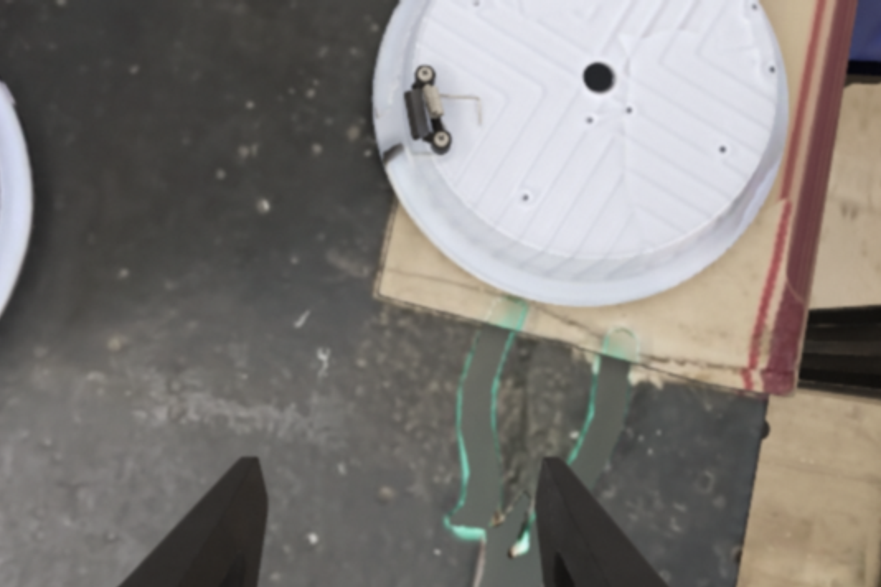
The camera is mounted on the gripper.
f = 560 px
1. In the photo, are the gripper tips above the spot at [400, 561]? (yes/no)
yes
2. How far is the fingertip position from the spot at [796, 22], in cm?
26.8cm
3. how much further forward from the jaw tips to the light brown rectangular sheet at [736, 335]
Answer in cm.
11.9cm
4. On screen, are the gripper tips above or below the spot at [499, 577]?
above
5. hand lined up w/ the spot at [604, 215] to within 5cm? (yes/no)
no
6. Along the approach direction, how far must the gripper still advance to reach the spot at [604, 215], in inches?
5.1in
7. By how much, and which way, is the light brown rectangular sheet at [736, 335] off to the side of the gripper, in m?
0.137m to the right
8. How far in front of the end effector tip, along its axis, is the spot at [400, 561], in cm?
6.5cm
